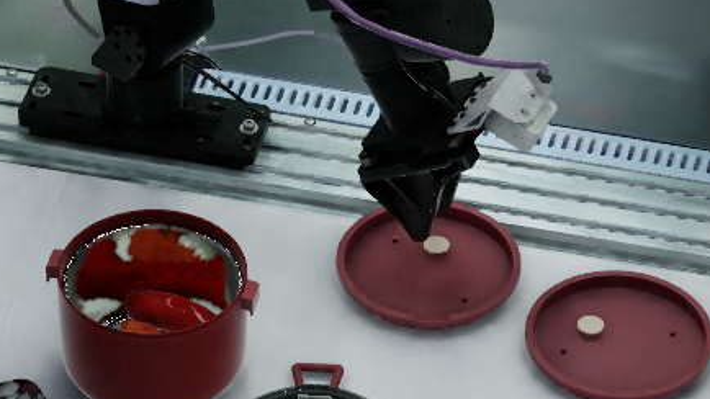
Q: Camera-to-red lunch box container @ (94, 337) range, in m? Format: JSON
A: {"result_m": 3.11}
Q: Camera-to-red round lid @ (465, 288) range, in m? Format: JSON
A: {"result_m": 3.28}
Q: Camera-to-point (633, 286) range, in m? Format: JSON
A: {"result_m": 3.28}
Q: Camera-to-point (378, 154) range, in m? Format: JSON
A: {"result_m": 3.22}
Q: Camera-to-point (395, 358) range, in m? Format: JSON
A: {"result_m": 3.22}
